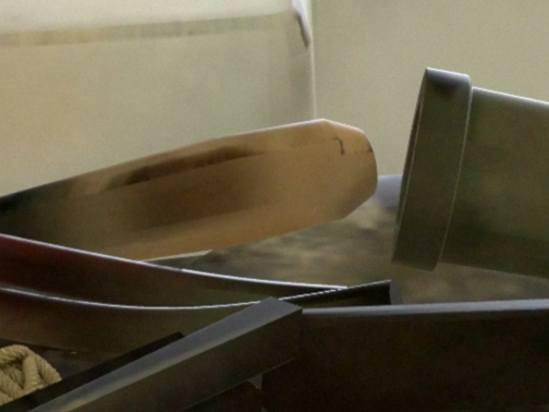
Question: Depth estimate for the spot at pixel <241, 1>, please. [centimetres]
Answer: About 57.2 cm.

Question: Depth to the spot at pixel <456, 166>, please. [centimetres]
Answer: About 52.2 cm.

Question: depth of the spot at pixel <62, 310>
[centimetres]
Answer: About 50.2 cm.

